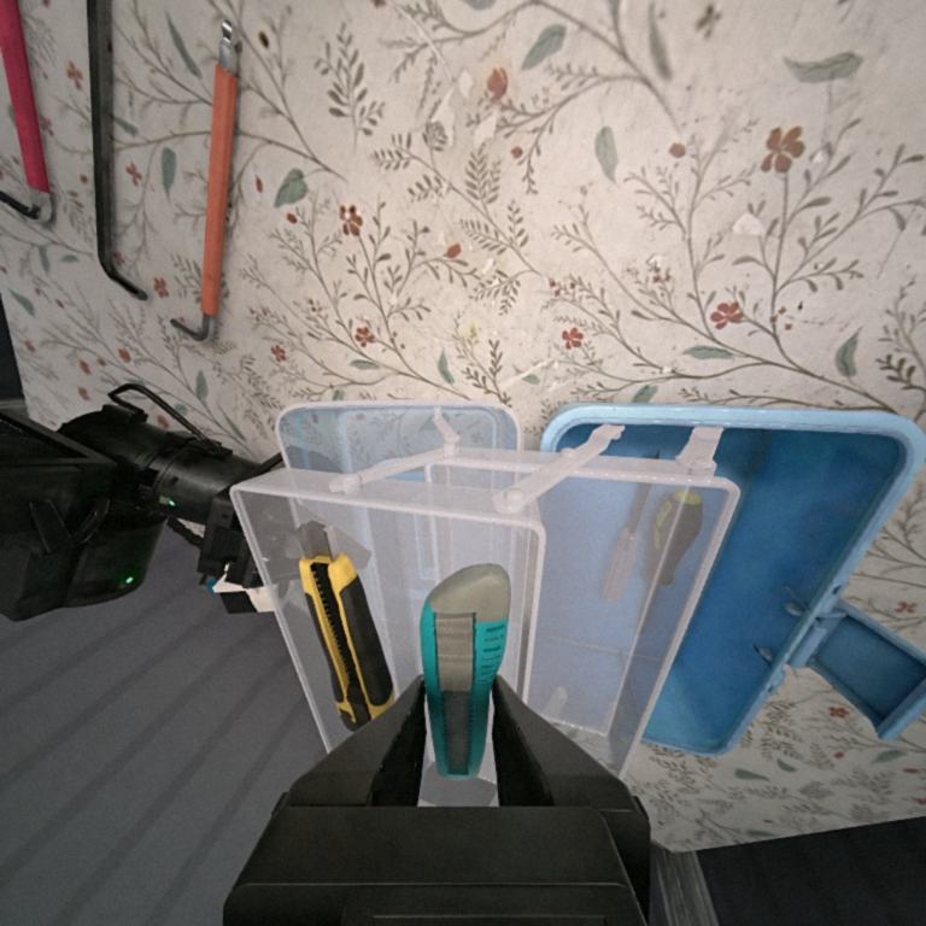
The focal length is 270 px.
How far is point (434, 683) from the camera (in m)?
0.112
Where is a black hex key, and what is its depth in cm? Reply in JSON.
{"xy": [104, 182], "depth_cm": 22.2}
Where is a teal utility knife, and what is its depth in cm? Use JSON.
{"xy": [482, 595], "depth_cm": 9.2}
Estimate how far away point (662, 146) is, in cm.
14.9
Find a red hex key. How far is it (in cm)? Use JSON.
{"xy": [24, 107], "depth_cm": 21.3}
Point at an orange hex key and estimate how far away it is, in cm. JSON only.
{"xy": [220, 146], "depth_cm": 19.0}
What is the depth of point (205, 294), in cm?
23.4
